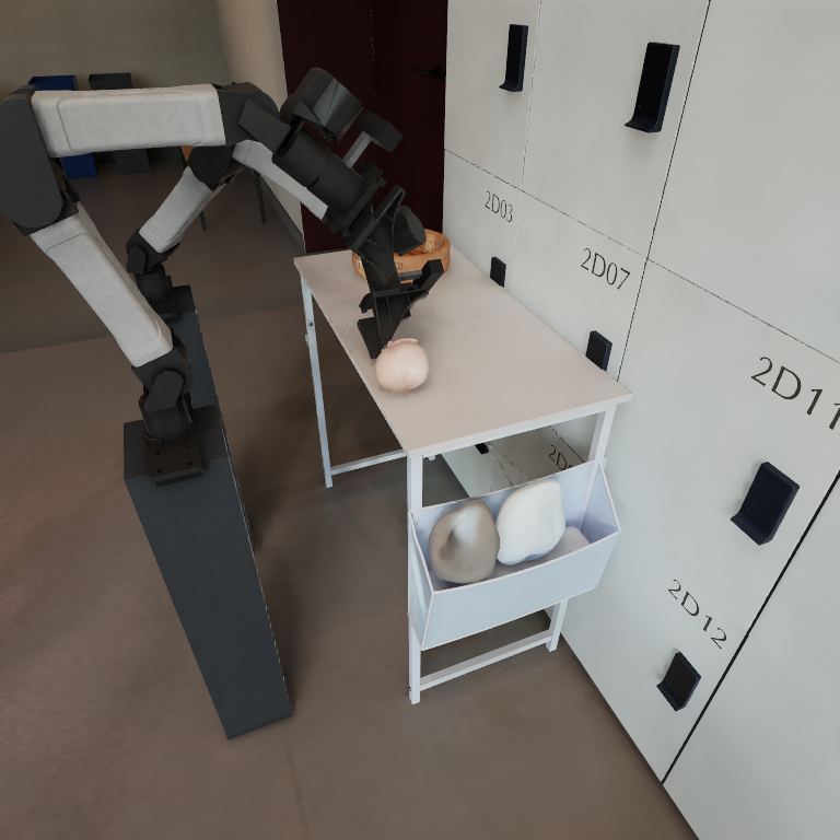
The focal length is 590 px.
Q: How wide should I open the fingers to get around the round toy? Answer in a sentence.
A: The physical width of the round toy comes out to 88 mm.
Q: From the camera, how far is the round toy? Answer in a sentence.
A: The round toy lies at roughly 940 mm from the camera.
